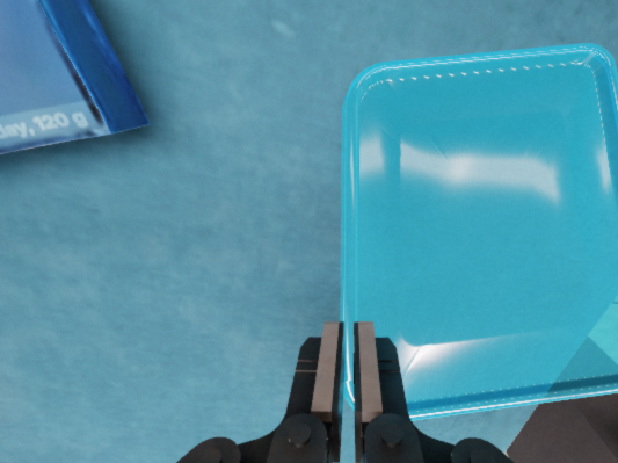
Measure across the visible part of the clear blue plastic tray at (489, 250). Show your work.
True size ≈ 13.6 cm
Endpoints: (465, 54), (509, 407)
Size in the image = √((509 - 465)² + (407 - 54)²) = 356 px
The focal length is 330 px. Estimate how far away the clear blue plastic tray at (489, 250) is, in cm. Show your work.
Depth = focal length · true size / size in the image = 330 · 13.6 / 356 = 12.6 cm
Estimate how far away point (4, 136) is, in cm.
11.5
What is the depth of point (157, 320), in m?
0.202
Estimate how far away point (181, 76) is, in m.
0.142
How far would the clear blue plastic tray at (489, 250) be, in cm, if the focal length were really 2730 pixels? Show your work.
Depth = focal length · true size / size in the image = 2730 · 13.6 / 356 = 104.3 cm
